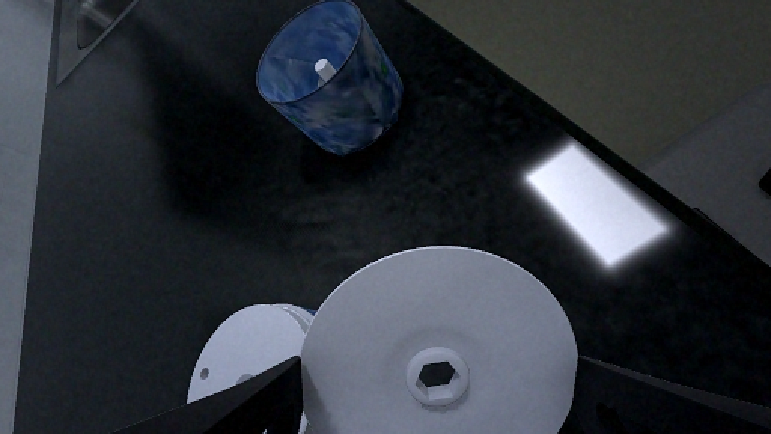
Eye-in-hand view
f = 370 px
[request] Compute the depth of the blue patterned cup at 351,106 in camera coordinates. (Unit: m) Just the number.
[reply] 0.251
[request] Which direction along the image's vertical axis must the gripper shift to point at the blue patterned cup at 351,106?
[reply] up
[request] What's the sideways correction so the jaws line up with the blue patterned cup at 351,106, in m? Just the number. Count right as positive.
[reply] -0.039
